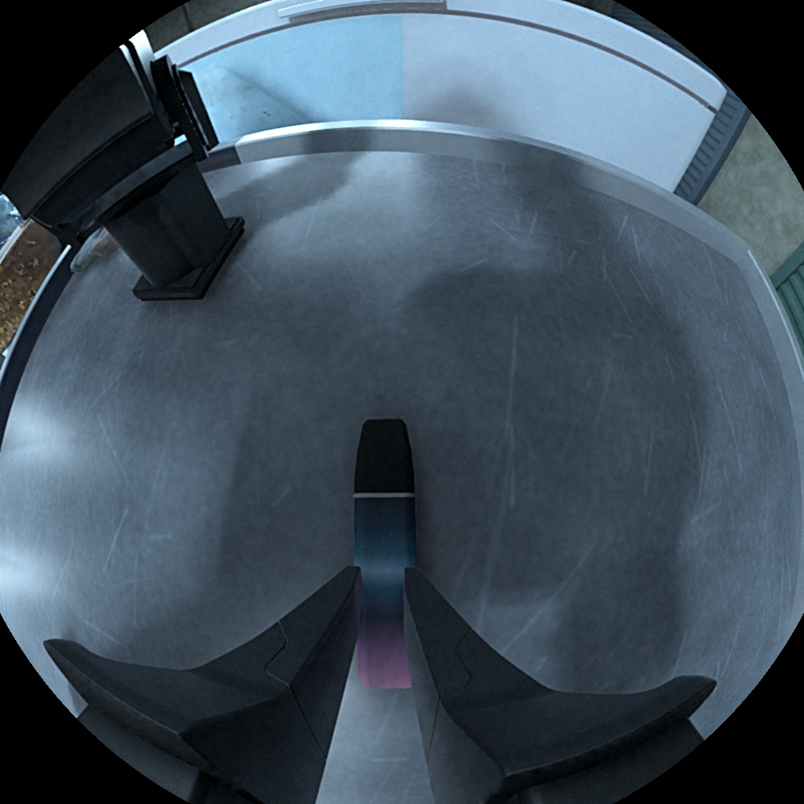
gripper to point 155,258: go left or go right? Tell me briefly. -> left
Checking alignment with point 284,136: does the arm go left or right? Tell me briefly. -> Easy: left.
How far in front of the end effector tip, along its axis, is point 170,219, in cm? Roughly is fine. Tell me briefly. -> Still 3 centimetres.
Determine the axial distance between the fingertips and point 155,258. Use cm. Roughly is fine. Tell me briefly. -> Close to 5 centimetres.
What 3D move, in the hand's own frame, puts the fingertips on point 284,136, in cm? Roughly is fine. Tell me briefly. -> It's 10 centimetres left, 27 centimetres up and 13 centimetres forward.
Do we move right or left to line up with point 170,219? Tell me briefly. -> Looks like left.
